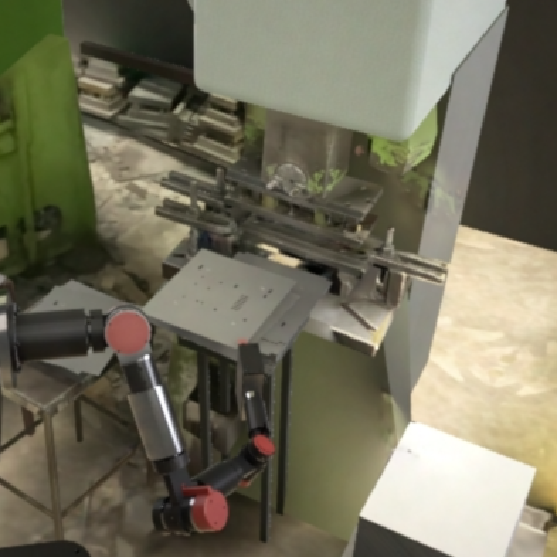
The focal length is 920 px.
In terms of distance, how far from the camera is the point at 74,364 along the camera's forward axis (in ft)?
7.342

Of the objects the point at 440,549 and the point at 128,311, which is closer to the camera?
the point at 128,311

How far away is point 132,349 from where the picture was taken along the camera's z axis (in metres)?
1.494

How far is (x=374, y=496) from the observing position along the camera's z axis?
1.774 m

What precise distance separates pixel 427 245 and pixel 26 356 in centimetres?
132.7

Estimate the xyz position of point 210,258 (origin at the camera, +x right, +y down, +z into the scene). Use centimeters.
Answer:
(-16.6, -4.9, 225.2)

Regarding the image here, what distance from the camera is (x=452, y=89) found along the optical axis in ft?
7.103

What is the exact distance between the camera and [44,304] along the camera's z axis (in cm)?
241.9

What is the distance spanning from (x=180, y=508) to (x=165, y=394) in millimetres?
188

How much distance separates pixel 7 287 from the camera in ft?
8.383

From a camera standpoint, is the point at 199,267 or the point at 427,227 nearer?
the point at 199,267

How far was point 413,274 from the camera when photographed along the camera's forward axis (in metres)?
2.213

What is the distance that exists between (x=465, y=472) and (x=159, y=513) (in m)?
0.643

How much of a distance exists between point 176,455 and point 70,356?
24.0 centimetres

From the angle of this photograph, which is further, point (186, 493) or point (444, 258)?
point (444, 258)

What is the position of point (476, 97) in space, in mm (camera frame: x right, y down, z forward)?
(537, -491, 2507)

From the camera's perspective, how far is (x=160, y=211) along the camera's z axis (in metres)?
2.333
